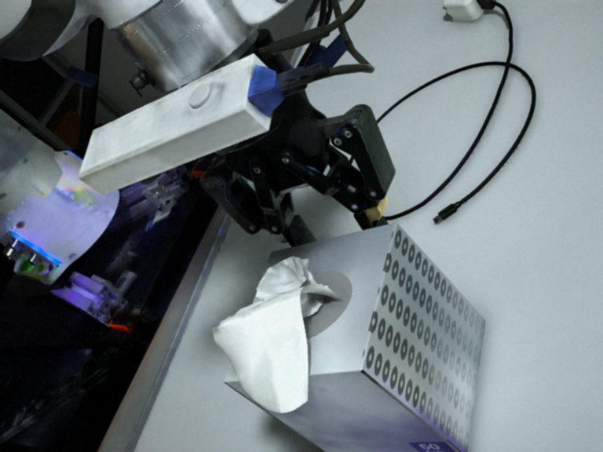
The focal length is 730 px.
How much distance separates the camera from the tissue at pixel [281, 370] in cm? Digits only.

43.3

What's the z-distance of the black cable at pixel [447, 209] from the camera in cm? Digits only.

63.9

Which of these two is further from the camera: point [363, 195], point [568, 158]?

point [568, 158]

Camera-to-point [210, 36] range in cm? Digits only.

41.6

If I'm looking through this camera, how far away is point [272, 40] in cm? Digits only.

45.4

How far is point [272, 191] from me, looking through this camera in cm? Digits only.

50.6

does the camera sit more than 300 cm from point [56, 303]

No

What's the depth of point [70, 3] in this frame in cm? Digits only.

41.9

